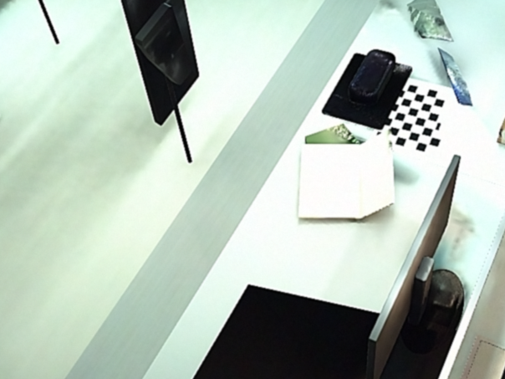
the desk monitor at pixel (425, 302) / the black case at pixel (384, 65) distance: 2.9 feet.
the black case at pixel (384, 65) width estimate: 0.4 feet.
camera-to-desk monitor at pixel (425, 302) distance: 6.3 feet.
